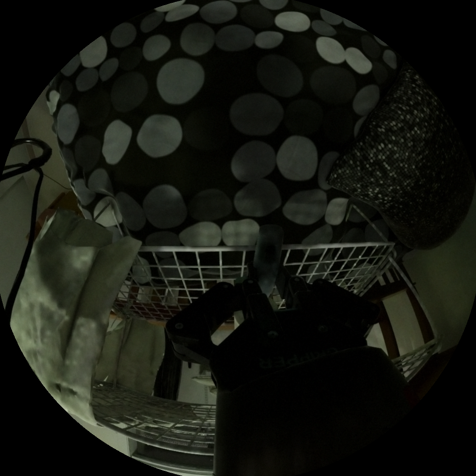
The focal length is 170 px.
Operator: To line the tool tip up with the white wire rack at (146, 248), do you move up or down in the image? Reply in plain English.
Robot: Seen from the hand camera, aiming at the white wire rack at (146, 248) calls for a shift up.
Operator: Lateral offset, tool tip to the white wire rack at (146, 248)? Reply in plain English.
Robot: The left/right gap between the gripper fingers and the white wire rack at (146, 248) measures 132 millimeters left.
